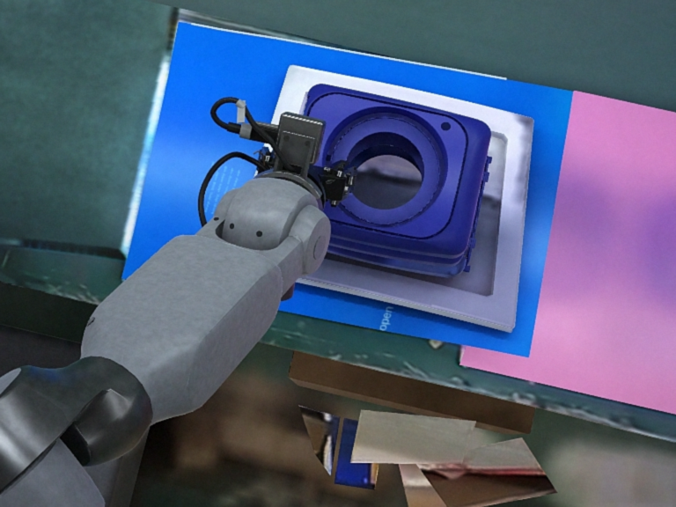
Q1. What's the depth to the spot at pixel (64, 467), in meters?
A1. about 0.73 m

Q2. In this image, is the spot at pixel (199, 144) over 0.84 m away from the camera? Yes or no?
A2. yes

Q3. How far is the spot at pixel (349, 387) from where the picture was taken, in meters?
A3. about 1.84 m

